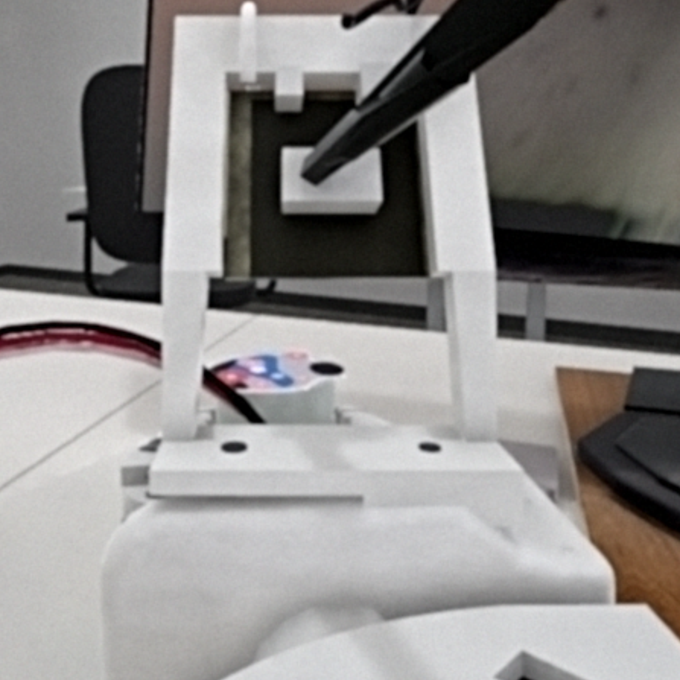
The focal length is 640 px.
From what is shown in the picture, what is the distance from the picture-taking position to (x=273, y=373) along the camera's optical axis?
0.526ft

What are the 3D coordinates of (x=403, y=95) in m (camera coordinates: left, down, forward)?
(-0.006, -0.024, 0.060)

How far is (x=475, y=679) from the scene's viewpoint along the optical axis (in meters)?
0.072

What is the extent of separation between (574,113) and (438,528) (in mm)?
279

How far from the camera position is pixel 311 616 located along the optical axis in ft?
0.282

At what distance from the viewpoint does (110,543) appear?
8.5 centimetres

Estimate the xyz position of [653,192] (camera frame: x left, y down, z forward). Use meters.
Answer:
(-0.144, -0.073, 0.309)

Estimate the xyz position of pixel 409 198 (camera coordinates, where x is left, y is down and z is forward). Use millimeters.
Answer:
(-10, -23, 97)

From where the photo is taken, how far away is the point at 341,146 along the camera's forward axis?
0.075 meters

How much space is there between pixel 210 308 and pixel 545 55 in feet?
5.200

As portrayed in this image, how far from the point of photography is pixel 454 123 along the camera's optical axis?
3.68 inches

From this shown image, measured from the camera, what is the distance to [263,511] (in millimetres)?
85

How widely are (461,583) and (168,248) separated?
57mm

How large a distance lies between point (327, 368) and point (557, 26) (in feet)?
0.788

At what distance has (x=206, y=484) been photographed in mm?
84

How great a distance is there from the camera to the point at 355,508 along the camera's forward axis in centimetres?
8.6

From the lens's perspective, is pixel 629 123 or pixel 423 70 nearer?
pixel 423 70

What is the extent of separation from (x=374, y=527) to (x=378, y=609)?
0.010 meters

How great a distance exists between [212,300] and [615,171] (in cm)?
158.4
